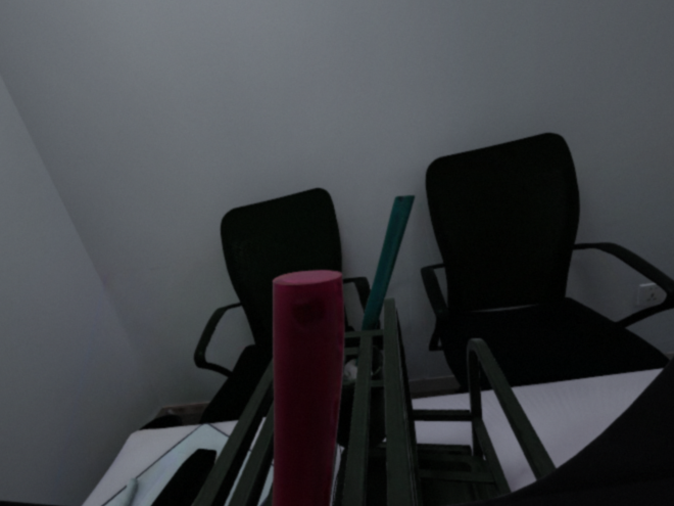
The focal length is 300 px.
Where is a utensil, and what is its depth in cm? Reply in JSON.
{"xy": [302, 461], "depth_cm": 9.2}
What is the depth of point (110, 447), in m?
1.36
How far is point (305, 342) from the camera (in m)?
0.09
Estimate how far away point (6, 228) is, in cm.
109.9
